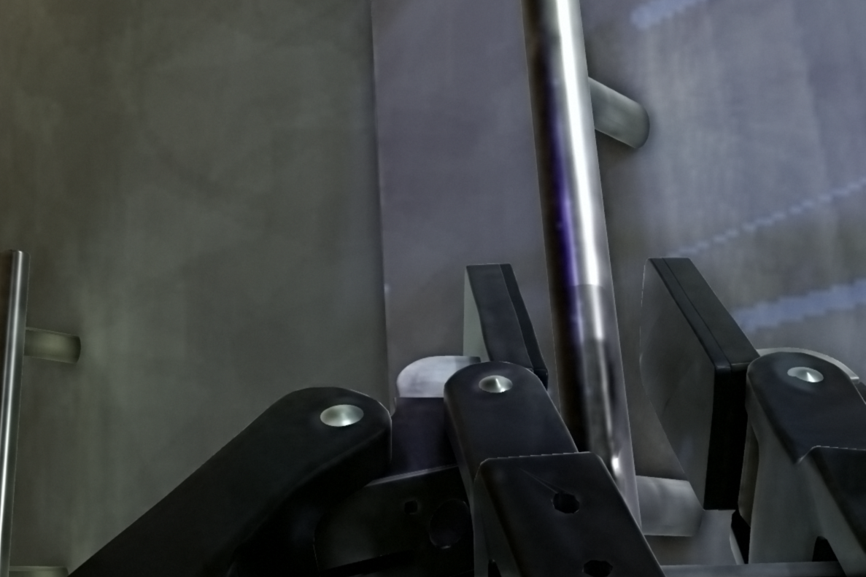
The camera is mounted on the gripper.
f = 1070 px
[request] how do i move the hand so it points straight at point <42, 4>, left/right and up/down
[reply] 172mm to the left, then 0mm up.
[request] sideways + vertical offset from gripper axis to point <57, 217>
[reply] 152mm to the left, then 68mm down.
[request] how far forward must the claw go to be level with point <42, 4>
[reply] 317mm.
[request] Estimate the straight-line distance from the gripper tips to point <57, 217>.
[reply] 288mm.
